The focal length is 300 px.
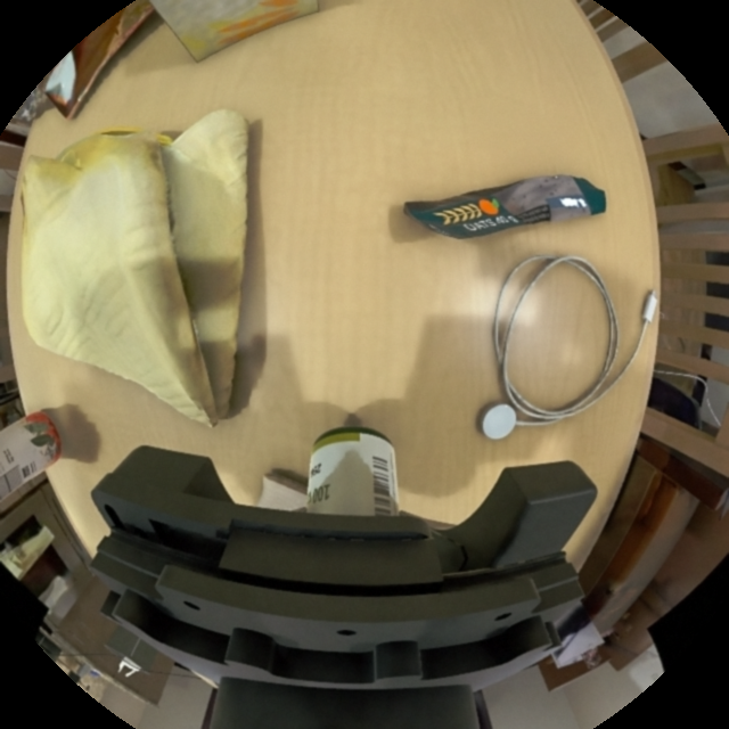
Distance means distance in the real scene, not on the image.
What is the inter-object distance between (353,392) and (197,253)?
0.13 metres

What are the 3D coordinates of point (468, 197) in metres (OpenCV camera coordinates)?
(0.066, -0.106, 0.160)

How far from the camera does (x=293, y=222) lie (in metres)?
0.17

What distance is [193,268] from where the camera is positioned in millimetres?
145

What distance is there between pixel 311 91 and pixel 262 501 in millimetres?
311

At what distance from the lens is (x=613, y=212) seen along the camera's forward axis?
0.17m

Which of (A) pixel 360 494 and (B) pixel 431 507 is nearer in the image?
(A) pixel 360 494

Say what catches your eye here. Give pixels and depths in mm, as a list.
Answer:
- white charger (497, 416): 196 mm
- snack bar (471, 214): 151 mm
- yellow towel (105, 257): 120 mm

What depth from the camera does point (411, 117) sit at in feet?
0.50

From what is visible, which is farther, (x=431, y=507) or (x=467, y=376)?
(x=431, y=507)

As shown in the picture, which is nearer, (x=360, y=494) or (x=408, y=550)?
(x=408, y=550)

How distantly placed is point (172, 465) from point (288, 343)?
148mm

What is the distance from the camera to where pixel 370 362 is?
0.19 meters

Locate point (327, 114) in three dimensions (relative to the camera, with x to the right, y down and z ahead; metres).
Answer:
(-0.025, -0.172, 0.152)

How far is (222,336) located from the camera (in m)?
0.17

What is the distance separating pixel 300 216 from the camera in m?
0.17

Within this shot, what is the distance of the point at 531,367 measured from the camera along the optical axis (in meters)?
0.20

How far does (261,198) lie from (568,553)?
47.5 centimetres
